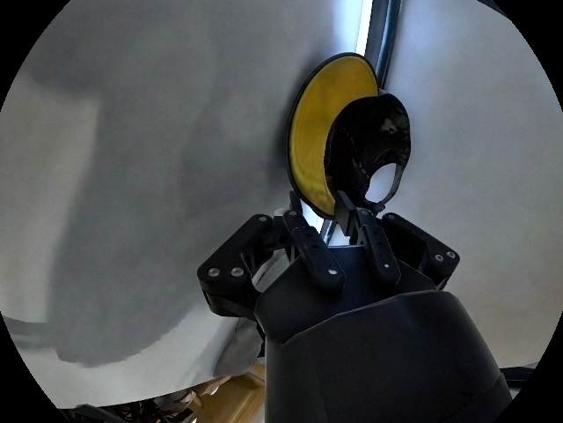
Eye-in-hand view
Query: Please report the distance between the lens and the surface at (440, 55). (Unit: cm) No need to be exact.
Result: 16cm
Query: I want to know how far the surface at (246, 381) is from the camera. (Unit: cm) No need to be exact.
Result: 106cm
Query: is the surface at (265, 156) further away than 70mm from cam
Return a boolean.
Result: True
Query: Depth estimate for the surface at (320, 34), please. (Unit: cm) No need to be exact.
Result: 12cm
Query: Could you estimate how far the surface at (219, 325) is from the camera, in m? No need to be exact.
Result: 0.19m
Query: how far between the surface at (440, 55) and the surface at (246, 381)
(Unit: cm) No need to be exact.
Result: 170cm
